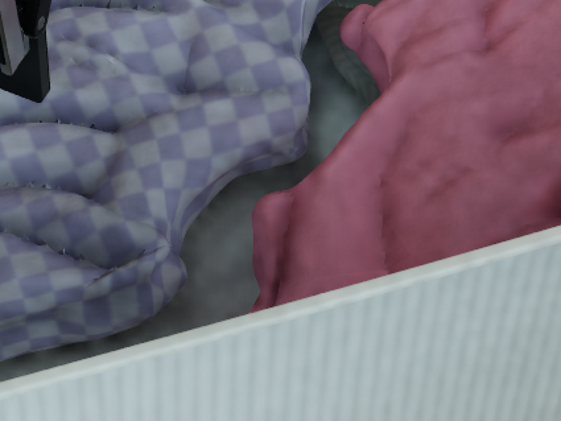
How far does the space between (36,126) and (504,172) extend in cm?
18.2

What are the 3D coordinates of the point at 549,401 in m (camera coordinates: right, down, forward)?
(0.096, 0.068, 0.902)

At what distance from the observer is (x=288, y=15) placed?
1009 mm

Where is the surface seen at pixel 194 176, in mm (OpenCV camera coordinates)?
(-33, -13, 969)

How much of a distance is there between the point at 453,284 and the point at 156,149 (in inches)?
7.50

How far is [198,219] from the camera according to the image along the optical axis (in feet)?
3.29

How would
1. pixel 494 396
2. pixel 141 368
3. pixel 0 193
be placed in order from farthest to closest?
1. pixel 0 193
2. pixel 494 396
3. pixel 141 368

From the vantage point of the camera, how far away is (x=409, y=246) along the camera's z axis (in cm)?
93.2

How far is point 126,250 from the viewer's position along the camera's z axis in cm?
94.3

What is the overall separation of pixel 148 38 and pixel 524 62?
5.87 inches

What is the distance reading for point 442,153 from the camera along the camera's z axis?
3.128 feet

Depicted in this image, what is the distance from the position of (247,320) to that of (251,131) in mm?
210

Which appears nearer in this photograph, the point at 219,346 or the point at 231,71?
the point at 219,346

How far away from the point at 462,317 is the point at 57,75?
23.3 cm

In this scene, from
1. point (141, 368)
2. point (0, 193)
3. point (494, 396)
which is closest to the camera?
point (141, 368)

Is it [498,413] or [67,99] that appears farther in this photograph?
[67,99]

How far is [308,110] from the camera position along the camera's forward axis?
99.5 cm

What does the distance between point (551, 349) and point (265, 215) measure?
0.13m

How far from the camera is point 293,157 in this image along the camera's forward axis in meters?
1.00

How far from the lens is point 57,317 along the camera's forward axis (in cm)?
94.6

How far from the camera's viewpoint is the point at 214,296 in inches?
38.55

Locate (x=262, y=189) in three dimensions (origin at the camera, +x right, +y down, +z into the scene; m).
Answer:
(-0.007, -0.008, 1.011)

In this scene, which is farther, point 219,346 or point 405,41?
point 405,41
